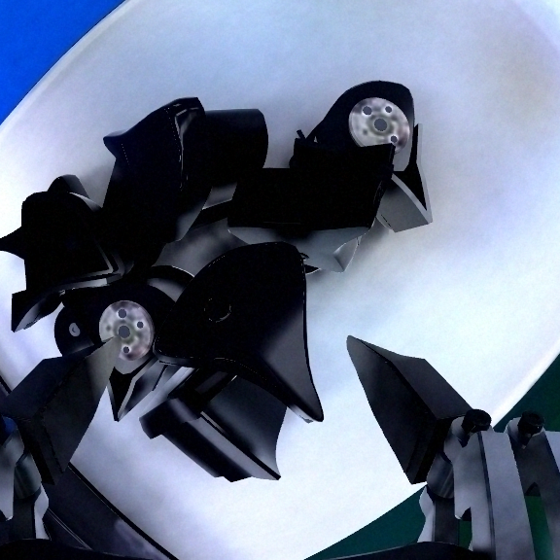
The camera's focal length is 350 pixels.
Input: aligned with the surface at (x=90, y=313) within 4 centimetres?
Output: no
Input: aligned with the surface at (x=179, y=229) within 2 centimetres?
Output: no
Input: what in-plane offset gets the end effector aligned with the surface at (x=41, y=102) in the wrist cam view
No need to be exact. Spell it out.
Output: left fourteen centimetres, then up twelve centimetres
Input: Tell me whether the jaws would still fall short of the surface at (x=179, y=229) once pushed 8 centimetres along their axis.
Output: no
